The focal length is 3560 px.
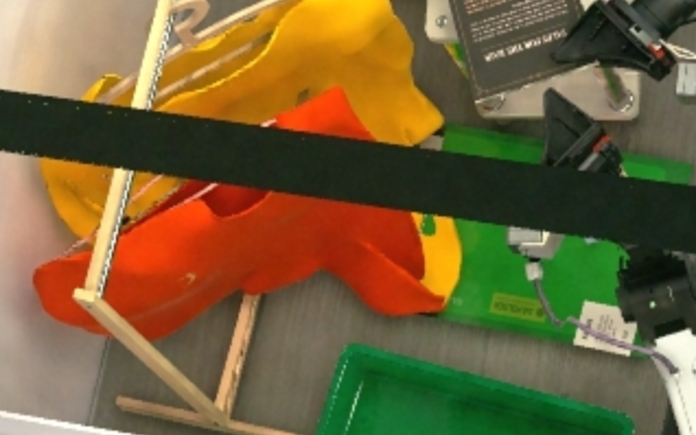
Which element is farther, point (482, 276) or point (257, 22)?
point (482, 276)

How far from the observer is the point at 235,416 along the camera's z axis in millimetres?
4412

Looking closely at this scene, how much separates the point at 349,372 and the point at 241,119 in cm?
36.1

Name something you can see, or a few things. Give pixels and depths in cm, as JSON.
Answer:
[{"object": "beige clothes hanger", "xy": [182, 31], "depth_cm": 400.9}, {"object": "wooden clothes rack", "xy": [99, 263], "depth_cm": 385.2}, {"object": "black book", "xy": [500, 38], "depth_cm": 399.7}]

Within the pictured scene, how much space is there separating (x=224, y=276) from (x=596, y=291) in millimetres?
453

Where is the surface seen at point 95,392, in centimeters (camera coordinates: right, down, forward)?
(-31.8, 22.0, 446.9)

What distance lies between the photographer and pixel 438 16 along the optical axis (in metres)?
4.108

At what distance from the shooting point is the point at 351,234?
4315 mm

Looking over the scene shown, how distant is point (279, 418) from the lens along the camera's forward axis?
4397 millimetres

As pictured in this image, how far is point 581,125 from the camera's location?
3874 mm

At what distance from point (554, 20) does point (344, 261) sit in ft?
1.747

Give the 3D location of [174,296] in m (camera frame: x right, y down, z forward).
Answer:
(-0.205, 0.093, 4.202)

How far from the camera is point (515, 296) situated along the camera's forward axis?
4.352 metres

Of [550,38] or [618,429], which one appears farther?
[618,429]

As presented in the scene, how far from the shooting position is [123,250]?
4.083 metres

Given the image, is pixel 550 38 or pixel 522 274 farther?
pixel 522 274

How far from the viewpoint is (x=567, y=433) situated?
430.1cm

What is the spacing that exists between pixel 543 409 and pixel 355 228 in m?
0.315
